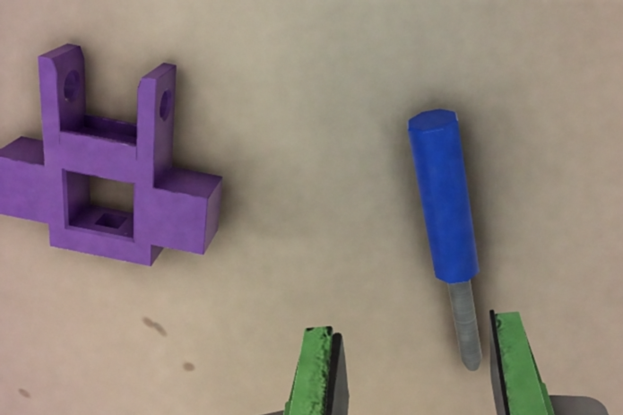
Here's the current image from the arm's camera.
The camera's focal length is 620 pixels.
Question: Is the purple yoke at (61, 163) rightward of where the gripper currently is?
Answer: No.

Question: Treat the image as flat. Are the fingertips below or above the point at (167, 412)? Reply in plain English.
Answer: The fingertips appear above the point at (167, 412) in the image.

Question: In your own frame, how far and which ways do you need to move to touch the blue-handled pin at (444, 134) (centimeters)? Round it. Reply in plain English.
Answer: That's 1 cm right, 4 cm up and 5 cm forward.

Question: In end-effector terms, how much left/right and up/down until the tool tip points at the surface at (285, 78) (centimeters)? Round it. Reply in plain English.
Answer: That's 4 cm left and 5 cm up.

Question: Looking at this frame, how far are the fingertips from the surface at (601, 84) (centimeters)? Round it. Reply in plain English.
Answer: That's about 10 cm.

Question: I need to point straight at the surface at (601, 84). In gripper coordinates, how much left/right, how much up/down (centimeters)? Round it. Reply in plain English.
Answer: The in-plane displacement from the gripper axis to the surface at (601, 84) amounts to 6 cm right and 5 cm up.

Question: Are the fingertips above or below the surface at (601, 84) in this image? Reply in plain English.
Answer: The fingertips appear below the surface at (601, 84) in the image.

